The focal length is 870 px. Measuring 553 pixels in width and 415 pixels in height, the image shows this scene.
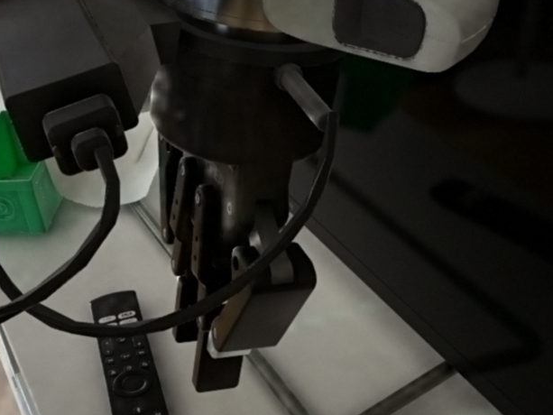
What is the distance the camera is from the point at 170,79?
1.078ft

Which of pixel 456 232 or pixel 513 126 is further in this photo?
pixel 456 232

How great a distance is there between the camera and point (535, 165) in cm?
45.9

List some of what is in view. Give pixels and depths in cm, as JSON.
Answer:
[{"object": "black remote control", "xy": [133, 412], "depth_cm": 59.6}]

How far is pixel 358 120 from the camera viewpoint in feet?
1.990

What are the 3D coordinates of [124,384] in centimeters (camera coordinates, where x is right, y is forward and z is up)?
(-10.9, 61.8, -12.8)

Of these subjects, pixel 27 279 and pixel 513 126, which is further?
pixel 27 279

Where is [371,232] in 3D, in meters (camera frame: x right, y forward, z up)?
(0.069, 0.636, -0.018)

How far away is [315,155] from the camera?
0.681 meters

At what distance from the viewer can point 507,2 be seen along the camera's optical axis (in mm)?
443

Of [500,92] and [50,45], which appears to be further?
[500,92]

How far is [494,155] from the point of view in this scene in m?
0.486

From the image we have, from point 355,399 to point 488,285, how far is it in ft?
0.480

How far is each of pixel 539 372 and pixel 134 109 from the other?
341 mm

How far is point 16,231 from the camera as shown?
0.822m

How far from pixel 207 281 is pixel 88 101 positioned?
144 mm

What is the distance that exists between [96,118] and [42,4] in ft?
0.248

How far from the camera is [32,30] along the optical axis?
0.902ft
